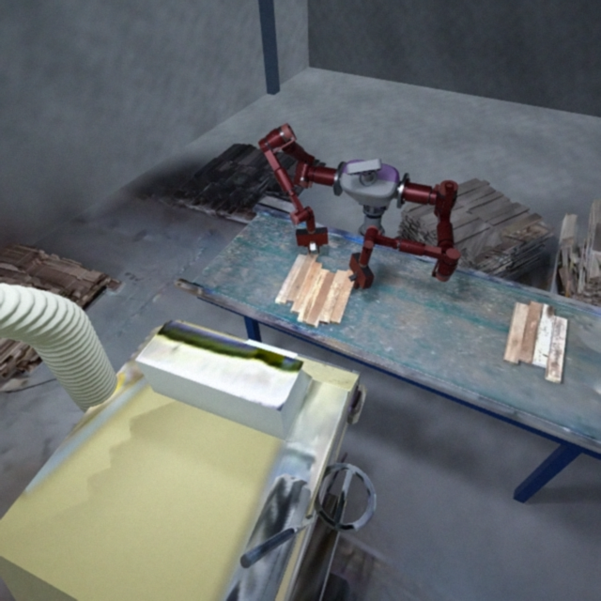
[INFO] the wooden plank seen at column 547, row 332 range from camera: 1.86 m
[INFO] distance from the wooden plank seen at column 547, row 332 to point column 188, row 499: 1.64 m
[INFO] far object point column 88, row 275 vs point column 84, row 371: Point column 88, row 275
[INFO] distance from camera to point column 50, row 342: 0.98 m
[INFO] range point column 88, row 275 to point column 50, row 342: 2.34 m
